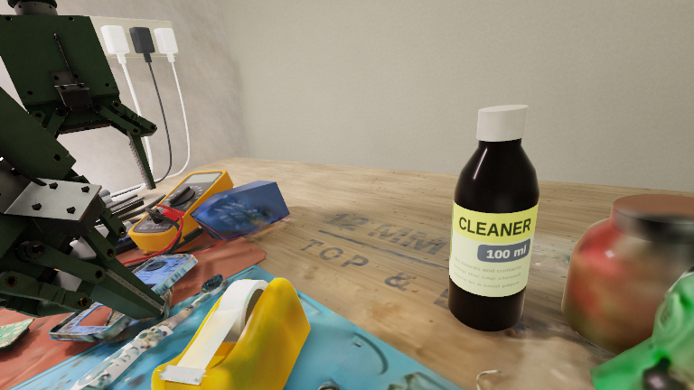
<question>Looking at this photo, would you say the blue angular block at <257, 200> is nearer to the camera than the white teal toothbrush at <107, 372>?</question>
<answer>No</answer>
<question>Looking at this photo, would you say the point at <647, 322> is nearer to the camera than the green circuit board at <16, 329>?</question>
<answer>Yes</answer>
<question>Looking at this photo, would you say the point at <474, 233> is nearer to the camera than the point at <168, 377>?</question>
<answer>No</answer>
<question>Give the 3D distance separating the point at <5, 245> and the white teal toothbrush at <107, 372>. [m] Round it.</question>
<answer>0.12</answer>
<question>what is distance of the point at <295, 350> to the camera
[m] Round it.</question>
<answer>0.23</answer>
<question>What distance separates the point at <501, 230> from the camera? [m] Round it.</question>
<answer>0.20</answer>
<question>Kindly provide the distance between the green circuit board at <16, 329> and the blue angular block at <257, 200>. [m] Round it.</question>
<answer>0.27</answer>
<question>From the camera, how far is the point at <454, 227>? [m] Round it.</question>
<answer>0.23</answer>
